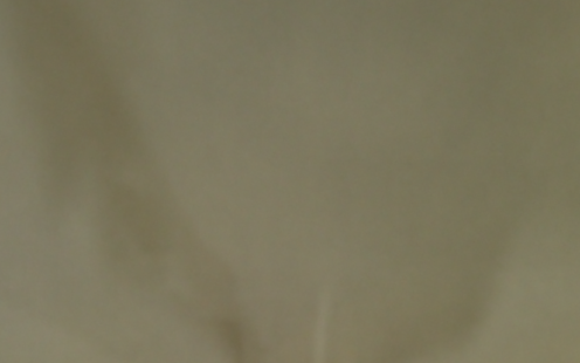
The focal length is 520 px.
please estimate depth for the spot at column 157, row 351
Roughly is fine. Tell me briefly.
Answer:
About 11cm from the camera.
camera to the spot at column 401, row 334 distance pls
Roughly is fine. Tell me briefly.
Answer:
Depth: 10cm.
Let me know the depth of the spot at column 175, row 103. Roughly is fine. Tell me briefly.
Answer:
9cm, roughly.
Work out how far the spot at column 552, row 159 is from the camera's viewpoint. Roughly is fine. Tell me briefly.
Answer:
Around 8cm.
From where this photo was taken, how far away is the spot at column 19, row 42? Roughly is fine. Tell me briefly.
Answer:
Its depth is about 8cm.
